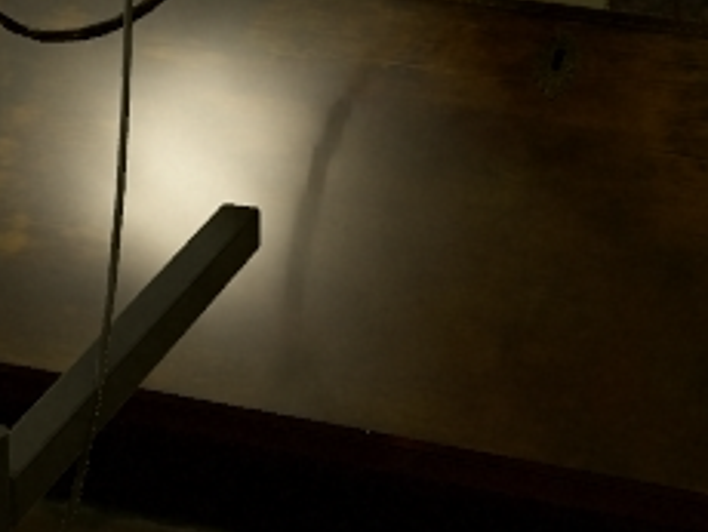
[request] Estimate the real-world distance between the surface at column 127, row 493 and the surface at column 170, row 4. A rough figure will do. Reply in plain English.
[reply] roughly 0.4 meters
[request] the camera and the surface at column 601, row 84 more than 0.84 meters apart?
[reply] yep
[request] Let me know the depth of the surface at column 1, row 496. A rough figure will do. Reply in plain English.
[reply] 1.1 meters, roughly.
